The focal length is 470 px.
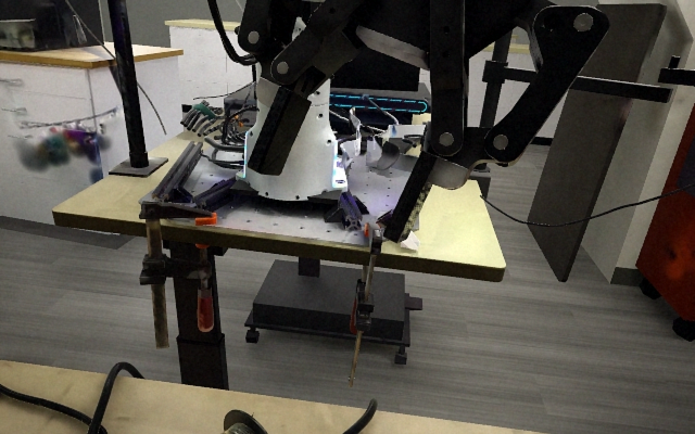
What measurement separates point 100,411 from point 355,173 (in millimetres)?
665

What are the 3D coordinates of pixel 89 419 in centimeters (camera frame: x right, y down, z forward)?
(-18.3, 14.4, 33.7)

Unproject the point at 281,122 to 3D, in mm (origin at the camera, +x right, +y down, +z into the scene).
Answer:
(-28, -40, 201)

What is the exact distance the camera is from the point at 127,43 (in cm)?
78.3

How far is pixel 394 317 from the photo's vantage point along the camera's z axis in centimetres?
175.7

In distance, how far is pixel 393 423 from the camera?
1.197ft

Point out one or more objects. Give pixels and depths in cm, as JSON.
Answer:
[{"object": "black cable", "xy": [2, 388], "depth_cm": 36.3}]

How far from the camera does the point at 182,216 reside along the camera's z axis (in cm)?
67.9

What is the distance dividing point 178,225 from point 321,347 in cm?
125.7

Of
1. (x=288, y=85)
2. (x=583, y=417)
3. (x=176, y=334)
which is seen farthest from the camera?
(x=176, y=334)

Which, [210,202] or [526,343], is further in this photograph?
[526,343]

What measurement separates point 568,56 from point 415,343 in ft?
6.02

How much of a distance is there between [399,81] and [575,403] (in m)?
1.31

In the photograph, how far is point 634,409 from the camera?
1.65m

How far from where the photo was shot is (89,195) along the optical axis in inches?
29.92

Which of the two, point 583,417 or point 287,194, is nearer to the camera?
point 287,194

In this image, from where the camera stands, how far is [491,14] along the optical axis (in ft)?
0.57

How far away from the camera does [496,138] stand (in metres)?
0.17
